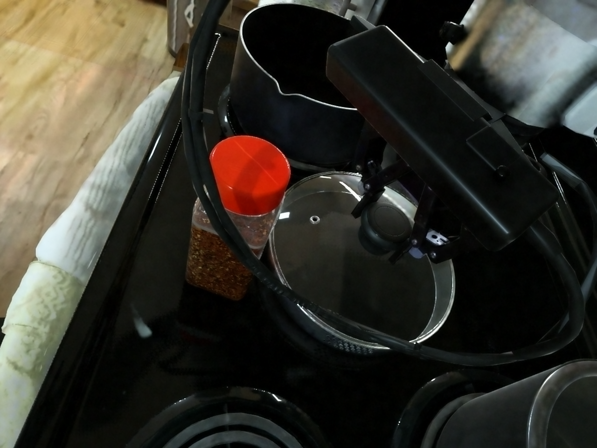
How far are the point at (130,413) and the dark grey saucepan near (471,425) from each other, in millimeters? 253 mm
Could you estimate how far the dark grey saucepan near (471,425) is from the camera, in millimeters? 290 mm
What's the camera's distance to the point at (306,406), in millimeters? 327 mm
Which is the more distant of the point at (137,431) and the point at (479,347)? the point at (479,347)
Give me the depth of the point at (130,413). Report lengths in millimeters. 287 mm
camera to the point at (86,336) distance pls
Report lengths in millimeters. 301 mm
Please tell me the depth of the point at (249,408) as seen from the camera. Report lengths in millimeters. 315 mm
